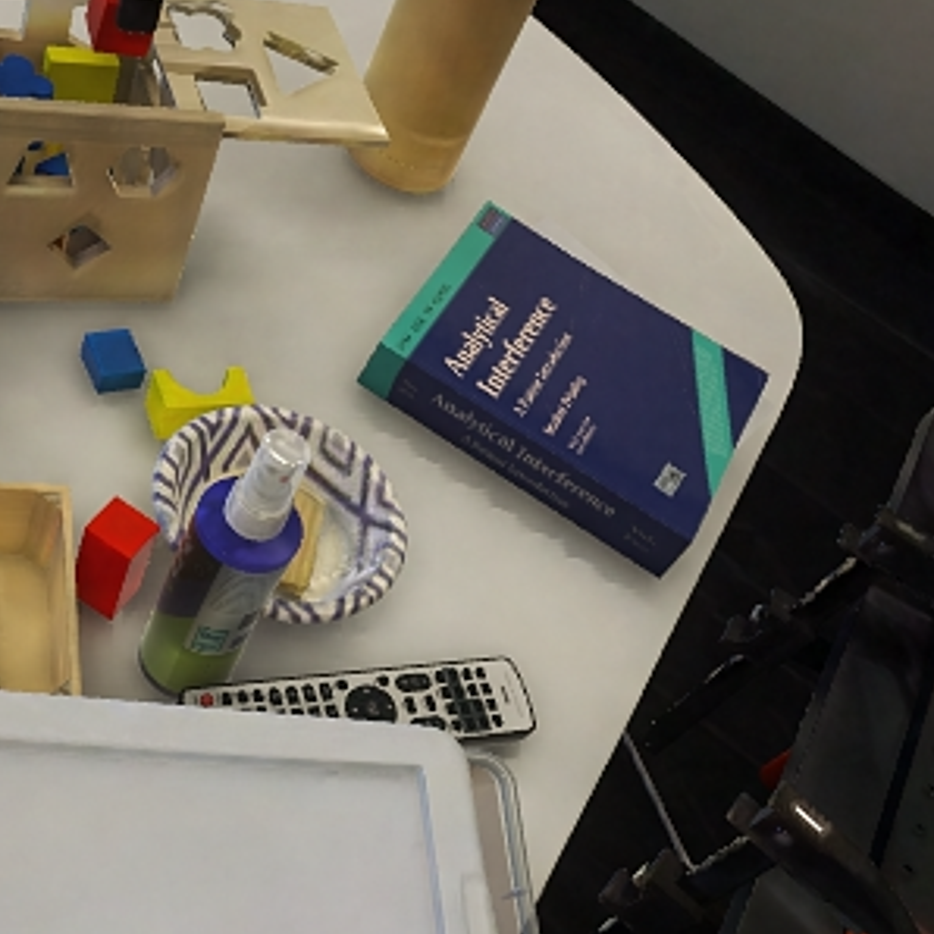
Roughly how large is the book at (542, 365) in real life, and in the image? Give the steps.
Real size ≈ 23.5 cm
Edge pixels: (423, 288), (720, 480)
Apparent size = √((720 - 423)² + (480 - 288)²) = 354 px
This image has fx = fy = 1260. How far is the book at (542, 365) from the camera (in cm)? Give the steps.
Depth = focal length · real size / apparent size = 1260 · 23.5 / 354 = 83.6 cm
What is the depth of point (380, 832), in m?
0.534
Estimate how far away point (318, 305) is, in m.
0.866
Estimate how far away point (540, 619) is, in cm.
78.4
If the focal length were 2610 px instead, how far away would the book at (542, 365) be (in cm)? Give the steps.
Depth = focal length · real size / apparent size = 2610 · 23.5 / 354 = 173.3 cm
